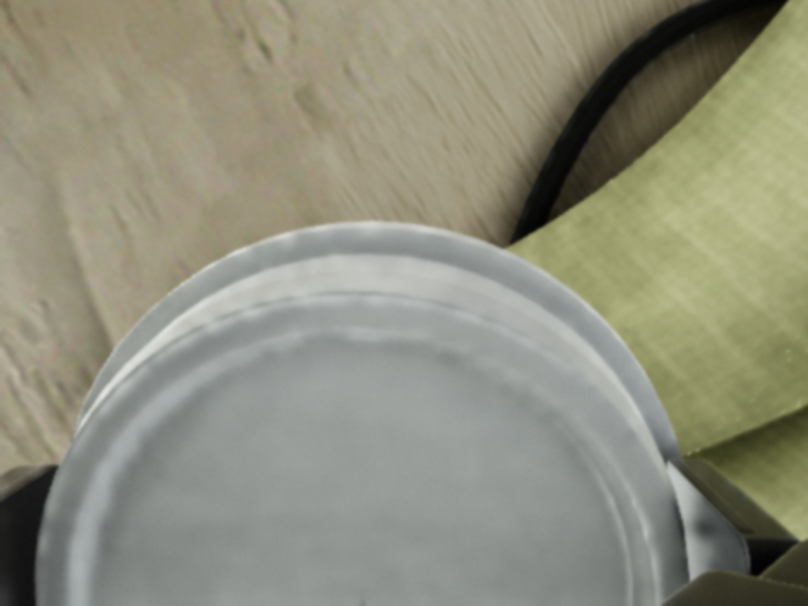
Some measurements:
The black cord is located 131 millimetres from the end effector's fingertips.
